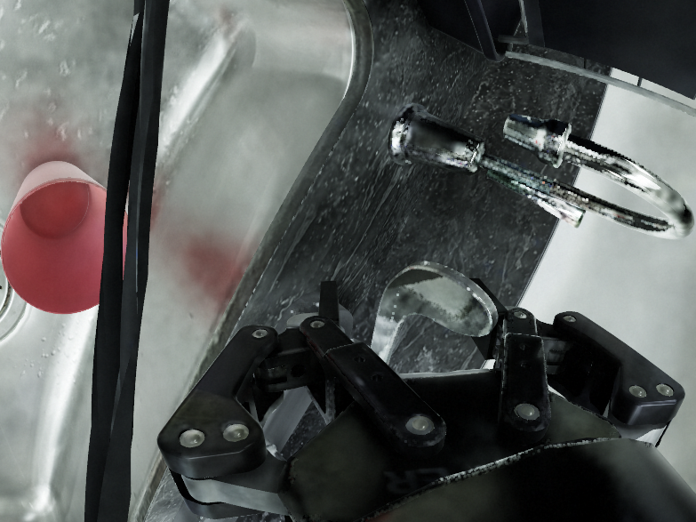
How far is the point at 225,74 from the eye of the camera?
245mm

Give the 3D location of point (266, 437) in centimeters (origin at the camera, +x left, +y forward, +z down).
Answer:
(5.3, 22.6, 11.7)

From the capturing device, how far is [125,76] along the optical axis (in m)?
0.079

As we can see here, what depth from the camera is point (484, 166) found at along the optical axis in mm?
203

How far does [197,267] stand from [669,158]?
0.349 meters

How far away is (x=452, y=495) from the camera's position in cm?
3.8

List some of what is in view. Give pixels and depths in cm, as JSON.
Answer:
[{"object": "tap lever handle", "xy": [420, 285], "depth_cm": 14.5}]

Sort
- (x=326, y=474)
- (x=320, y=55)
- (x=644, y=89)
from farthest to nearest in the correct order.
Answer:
1. (x=320, y=55)
2. (x=644, y=89)
3. (x=326, y=474)

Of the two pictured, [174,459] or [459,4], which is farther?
[459,4]

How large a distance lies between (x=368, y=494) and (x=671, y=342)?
0.252 meters

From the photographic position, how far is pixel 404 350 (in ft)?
0.869

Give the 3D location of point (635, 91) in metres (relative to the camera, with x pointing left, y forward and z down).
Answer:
(-0.145, 0.137, -0.084)

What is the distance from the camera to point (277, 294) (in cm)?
20.6

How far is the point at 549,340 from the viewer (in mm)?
119

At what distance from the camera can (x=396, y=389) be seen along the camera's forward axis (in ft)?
0.278

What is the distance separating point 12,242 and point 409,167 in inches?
10.21

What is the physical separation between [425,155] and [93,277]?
0.705ft

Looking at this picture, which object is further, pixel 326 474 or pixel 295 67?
pixel 295 67
